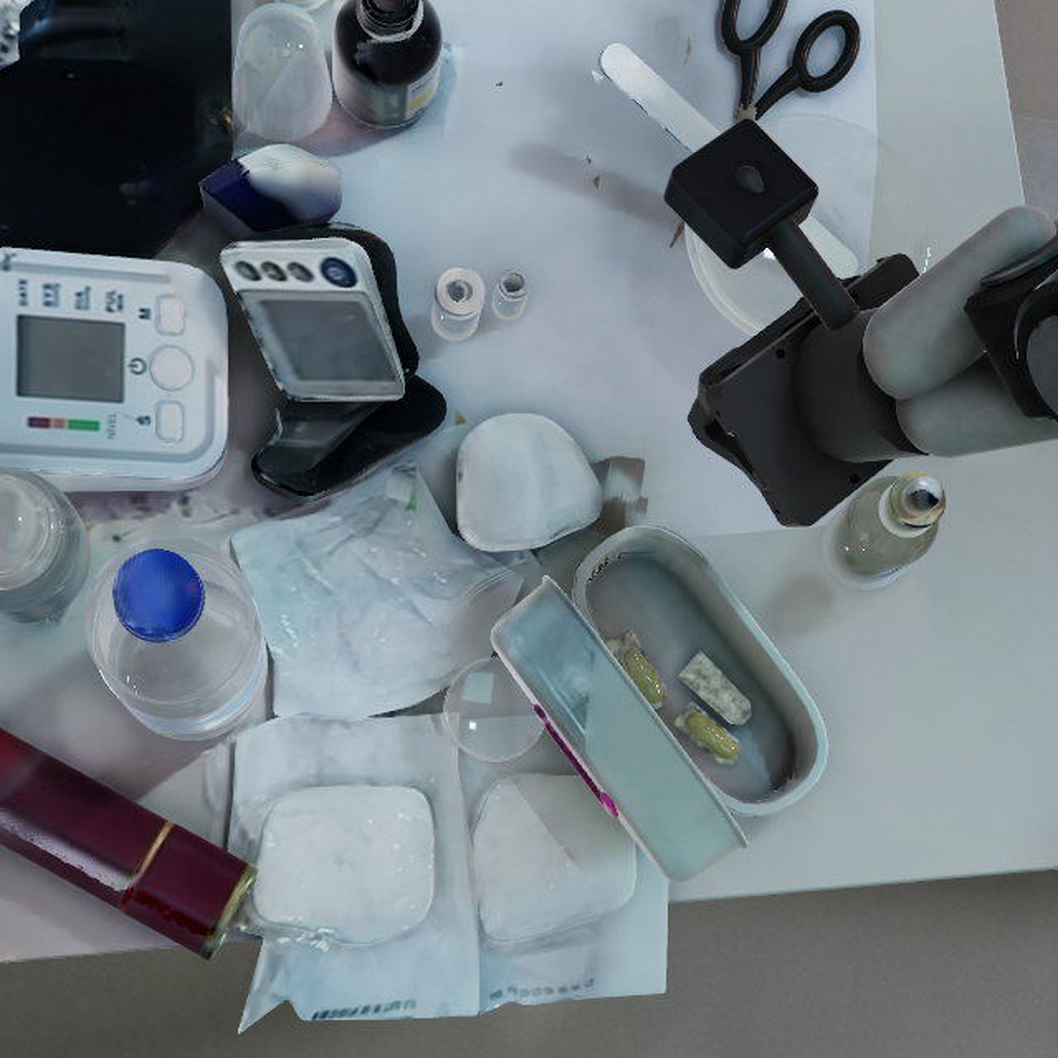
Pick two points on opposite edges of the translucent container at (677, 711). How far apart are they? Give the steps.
Real span ~ 13.6 cm
Edge pixels: (575, 575), (757, 817)
Span in the image = sqrt((757 - 575)**2 + (817 - 575)**2) = 303 px
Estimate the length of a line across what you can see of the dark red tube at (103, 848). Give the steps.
Real span ~ 4.3 cm
Edge pixels: (82, 889), (130, 800)
Span in the image = sqrt((130 - 82)**2 + (889 - 800)**2) = 101 px
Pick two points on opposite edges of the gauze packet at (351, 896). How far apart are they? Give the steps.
Real span ~ 13.5 cm
Edge pixels: (338, 717), (360, 1019)
Span in the image = sqrt((360 - 338)**2 + (1019 - 717)**2) = 303 px
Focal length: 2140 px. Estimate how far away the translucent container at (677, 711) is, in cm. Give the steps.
Depth = focal length * real span / span in the image = 2140 * 13.6 / 303 = 96.1 cm
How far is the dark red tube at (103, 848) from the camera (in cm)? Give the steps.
Depth = focal length * real span / span in the image = 2140 * 4.3 / 101 = 91.1 cm
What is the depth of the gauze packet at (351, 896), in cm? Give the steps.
Depth = focal length * real span / span in the image = 2140 * 13.5 / 303 = 95.3 cm
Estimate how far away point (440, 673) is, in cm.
98.6
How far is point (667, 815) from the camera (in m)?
0.89
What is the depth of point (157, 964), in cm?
167.5
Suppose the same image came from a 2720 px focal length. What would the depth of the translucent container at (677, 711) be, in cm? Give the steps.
Depth = focal length * real span / span in the image = 2720 * 13.6 / 303 = 122.1 cm
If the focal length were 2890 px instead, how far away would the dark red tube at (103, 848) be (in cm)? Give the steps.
Depth = focal length * real span / span in the image = 2890 * 4.3 / 101 = 123.0 cm
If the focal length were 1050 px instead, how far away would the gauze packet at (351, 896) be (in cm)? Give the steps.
Depth = focal length * real span / span in the image = 1050 * 13.5 / 303 = 46.8 cm
